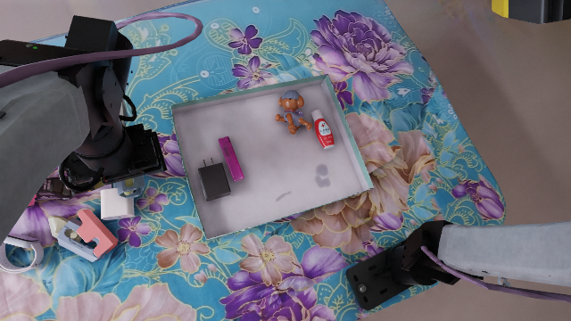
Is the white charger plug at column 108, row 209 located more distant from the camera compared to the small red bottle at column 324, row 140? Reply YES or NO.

NO

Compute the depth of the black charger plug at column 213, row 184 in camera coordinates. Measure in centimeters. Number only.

53.8

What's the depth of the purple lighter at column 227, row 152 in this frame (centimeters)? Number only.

57.8

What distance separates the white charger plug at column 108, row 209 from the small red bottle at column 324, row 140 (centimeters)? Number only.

36.8

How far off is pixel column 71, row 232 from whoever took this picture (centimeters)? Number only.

49.1

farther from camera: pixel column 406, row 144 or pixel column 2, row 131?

pixel column 406, row 144

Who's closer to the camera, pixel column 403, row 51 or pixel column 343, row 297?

pixel column 343, row 297

